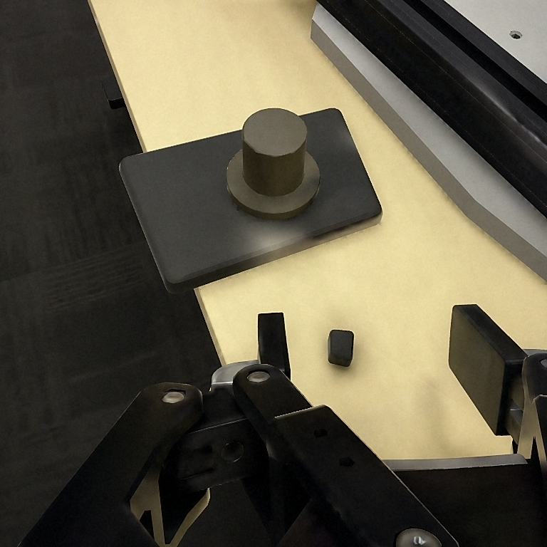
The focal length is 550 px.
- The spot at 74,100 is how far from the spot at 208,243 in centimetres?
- about 116.7 centimeters
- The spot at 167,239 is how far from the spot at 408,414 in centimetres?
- about 10.9 centimeters
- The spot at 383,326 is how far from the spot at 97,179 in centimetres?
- about 103.3 centimeters
